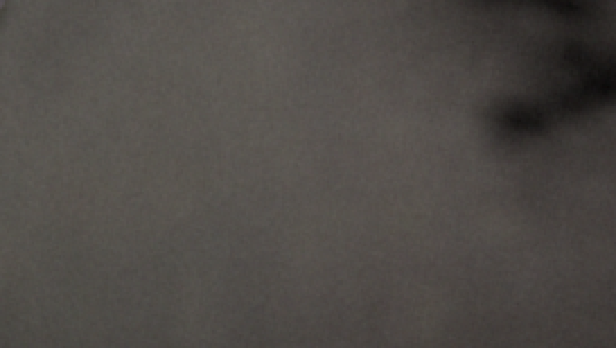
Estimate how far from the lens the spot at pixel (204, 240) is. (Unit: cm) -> 6.8 cm
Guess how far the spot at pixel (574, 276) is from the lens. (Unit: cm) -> 7.0 cm
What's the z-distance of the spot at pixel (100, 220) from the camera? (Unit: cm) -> 6.7 cm
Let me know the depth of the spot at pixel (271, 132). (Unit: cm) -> 6.8 cm
